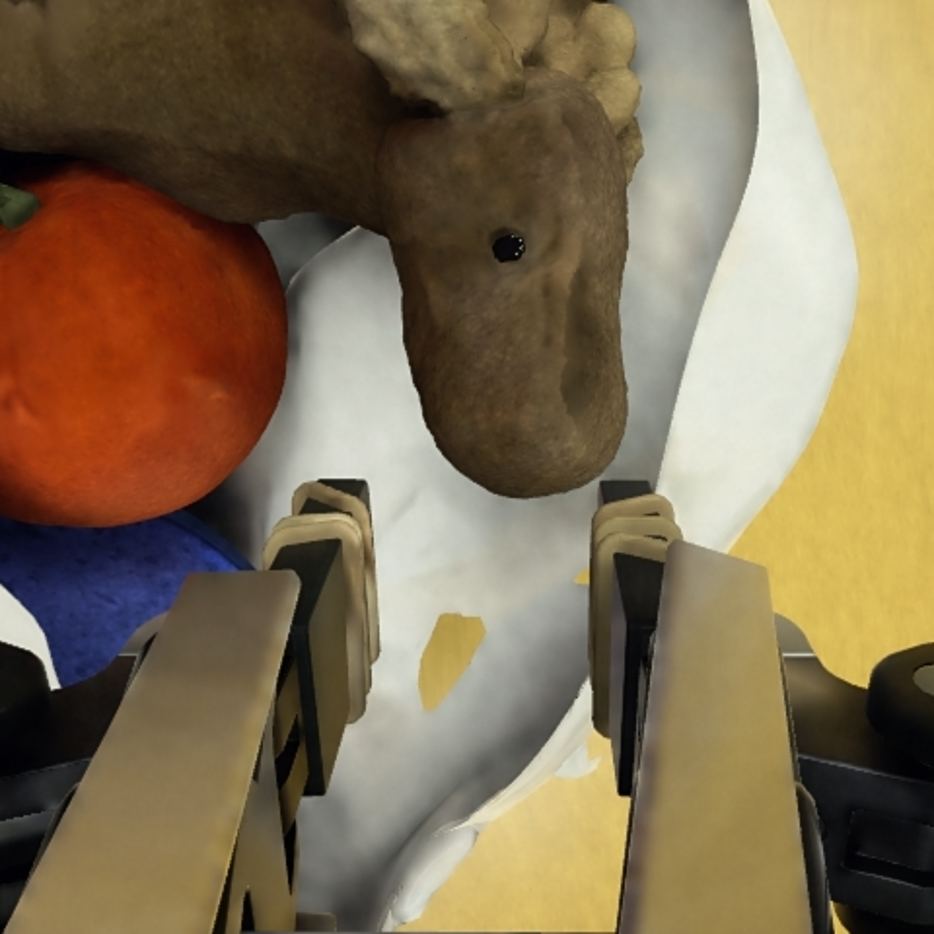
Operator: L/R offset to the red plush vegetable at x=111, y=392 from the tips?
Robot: left: 7.3 cm
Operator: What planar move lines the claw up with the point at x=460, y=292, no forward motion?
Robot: left: 0.6 cm, up: 2.7 cm
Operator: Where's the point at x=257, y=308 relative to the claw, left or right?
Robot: left
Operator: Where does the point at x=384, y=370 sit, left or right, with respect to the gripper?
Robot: left
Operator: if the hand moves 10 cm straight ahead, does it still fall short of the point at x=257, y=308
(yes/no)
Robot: no
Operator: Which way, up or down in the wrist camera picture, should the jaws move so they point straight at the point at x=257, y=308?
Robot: up
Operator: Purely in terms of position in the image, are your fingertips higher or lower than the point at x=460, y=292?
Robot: lower
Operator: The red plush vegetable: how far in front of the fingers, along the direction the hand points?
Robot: about 5.0 cm
